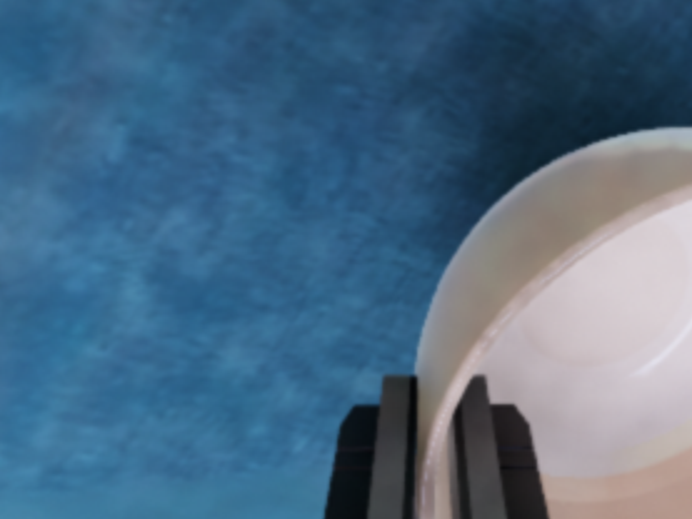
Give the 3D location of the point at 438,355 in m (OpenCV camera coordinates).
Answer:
(0.016, 0.015, 0.123)

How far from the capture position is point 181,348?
0.196 metres

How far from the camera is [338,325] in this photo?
0.198 meters

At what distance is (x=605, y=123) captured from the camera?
177 millimetres

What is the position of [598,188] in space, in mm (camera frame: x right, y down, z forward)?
(41, -12, 111)

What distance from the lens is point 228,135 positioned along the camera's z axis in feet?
0.551

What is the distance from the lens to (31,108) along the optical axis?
0.160 meters

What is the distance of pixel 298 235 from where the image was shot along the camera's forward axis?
0.183m

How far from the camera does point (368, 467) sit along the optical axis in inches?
4.85

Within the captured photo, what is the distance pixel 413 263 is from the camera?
191mm

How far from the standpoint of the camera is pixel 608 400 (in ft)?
0.617

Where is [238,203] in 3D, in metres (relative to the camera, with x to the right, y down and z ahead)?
(-0.025, -0.015, 0.177)
